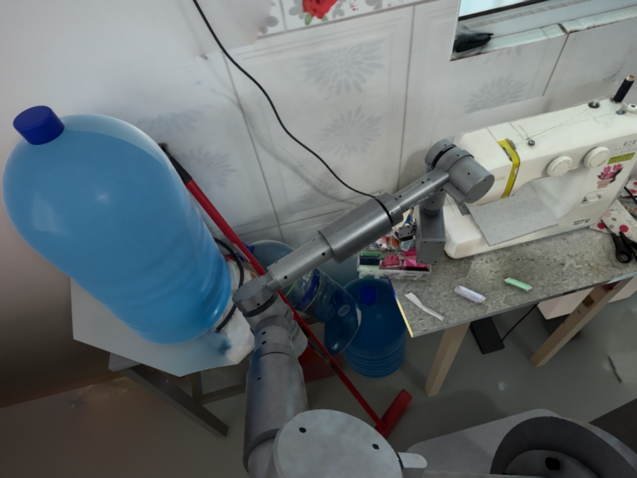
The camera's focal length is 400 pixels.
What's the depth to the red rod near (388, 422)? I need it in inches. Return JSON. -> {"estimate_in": 52.9}
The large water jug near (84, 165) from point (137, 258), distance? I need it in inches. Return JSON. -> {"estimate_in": 6.3}
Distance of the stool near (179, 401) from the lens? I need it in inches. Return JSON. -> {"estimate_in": 43.8}
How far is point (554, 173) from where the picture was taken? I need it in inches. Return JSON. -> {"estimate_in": 29.8}
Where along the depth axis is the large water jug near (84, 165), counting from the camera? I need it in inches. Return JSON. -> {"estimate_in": 22.1}
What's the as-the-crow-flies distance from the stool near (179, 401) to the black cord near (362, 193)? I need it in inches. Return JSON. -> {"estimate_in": 30.4}
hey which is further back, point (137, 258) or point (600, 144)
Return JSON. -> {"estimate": "point (600, 144)"}
